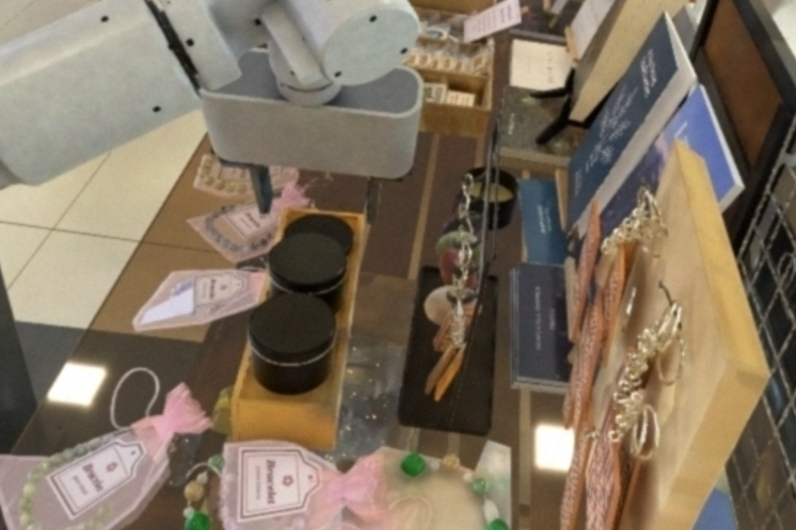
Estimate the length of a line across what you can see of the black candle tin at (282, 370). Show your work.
Actual size ≈ 6.0 cm
Edge pixels: (252, 371), (331, 369)
Apparent size = sqrt((331 - 252)^2 + (371 - 369)^2) = 79 px
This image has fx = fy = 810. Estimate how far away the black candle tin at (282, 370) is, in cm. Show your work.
Distance from the camera = focal length * actual size / apparent size = 810 * 6.0 / 79 = 61.5 cm
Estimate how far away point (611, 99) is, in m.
0.884
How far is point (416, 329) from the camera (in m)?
0.755
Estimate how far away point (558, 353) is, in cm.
73.1
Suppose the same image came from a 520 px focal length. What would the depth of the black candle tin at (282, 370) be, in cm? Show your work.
Distance from the camera = focal length * actual size / apparent size = 520 * 6.0 / 79 = 39.5 cm
